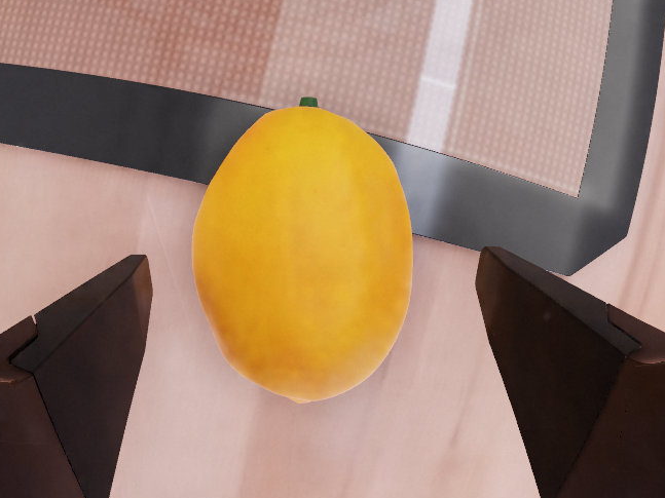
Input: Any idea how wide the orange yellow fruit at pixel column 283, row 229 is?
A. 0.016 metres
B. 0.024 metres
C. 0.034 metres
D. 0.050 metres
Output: D
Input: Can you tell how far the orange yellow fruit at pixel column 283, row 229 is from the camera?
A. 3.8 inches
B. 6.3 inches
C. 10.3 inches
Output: A
